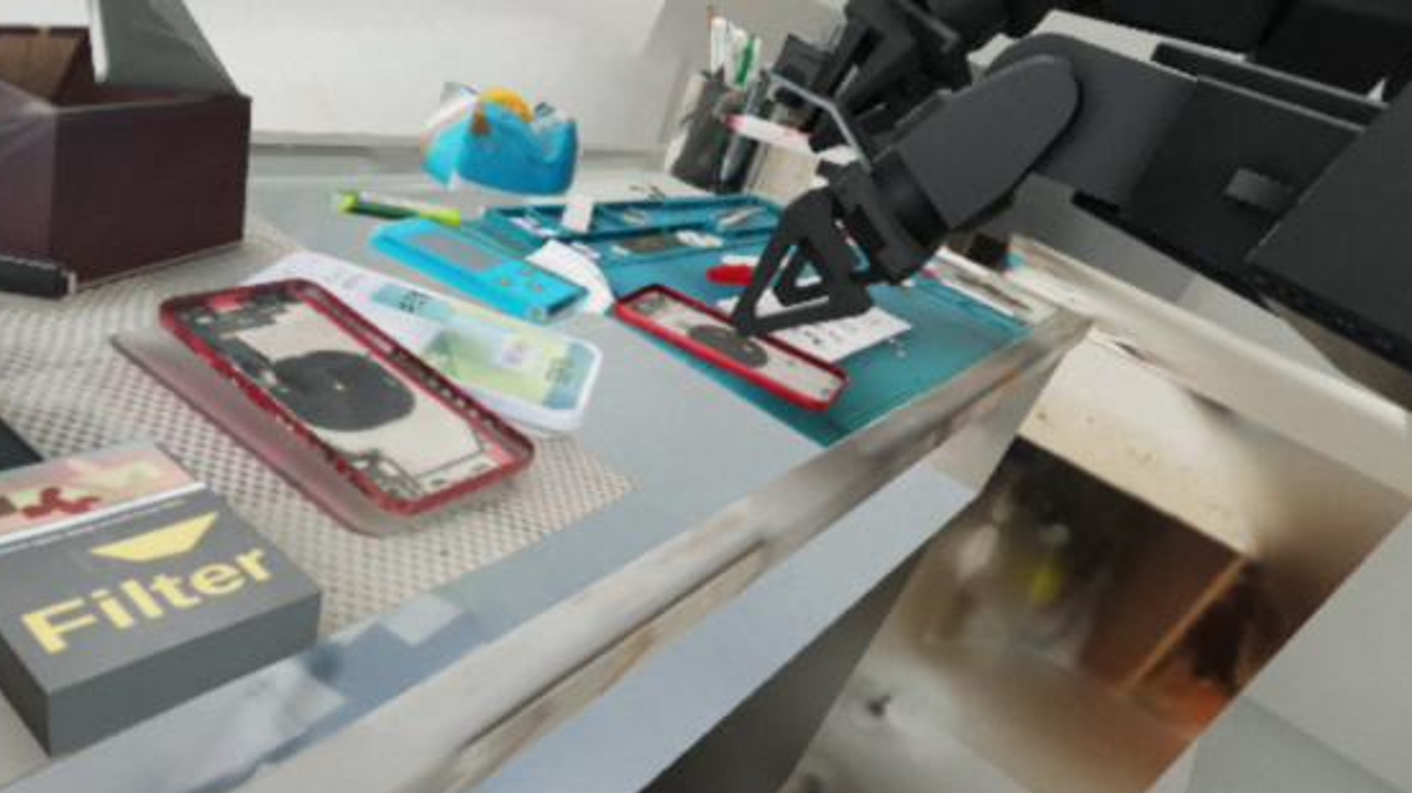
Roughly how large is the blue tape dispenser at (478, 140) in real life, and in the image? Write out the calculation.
Actual size ≈ 12.0 cm
Edges: (425, 134), (577, 151)
Size in pixels = sqrt((577 - 425)^2 + (151 - 134)^2) = 153 px
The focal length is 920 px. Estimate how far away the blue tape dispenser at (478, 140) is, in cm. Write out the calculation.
Distance = focal length * actual size / size in pixels = 920 * 12.0 / 153 = 72.2 cm
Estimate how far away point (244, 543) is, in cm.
26.4
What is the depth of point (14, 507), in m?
0.248
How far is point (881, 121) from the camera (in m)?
0.645
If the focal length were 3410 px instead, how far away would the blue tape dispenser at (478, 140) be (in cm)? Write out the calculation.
Distance = focal length * actual size / size in pixels = 3410 * 12.0 / 153 = 267.5 cm
